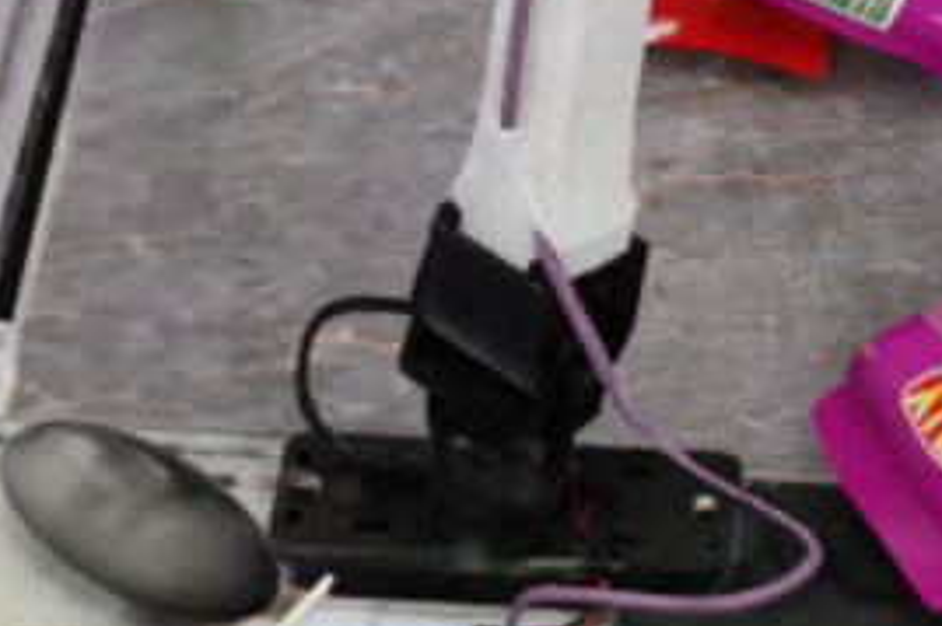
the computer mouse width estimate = 0.06 m
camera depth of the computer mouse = 1.89 m
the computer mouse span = 0.11 m
